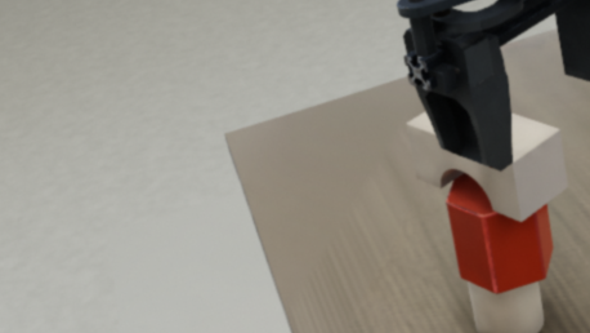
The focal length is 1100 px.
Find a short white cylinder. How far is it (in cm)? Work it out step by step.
Pixel: (523, 316)
Opposite edges: (474, 313), (543, 313)
Apparent size = 543 - 474 = 69 px
True size ≈ 3.1 cm
Distance = focal length × true size / apparent size = 1100 × 3.1 / 69 = 49.4 cm
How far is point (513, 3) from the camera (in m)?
0.332
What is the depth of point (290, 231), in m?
0.595
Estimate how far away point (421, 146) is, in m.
0.472
